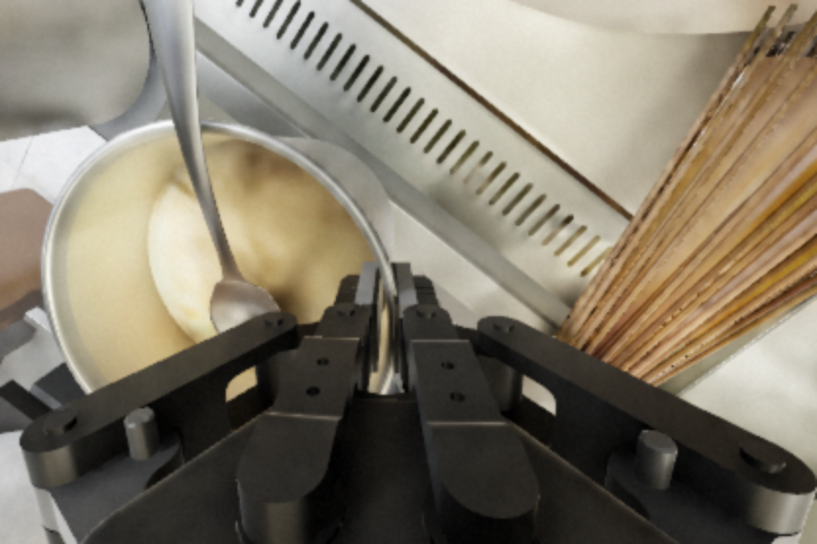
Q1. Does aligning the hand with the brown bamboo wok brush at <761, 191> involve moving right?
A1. Yes

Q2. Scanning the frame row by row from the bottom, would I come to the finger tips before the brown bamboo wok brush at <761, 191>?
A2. Yes

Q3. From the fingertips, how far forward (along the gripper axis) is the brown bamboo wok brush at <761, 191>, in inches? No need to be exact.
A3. 2 inches

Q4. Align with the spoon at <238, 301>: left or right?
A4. Left

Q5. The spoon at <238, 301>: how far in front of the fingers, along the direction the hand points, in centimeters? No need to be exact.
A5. 2 centimeters

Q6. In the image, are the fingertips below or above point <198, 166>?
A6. Below

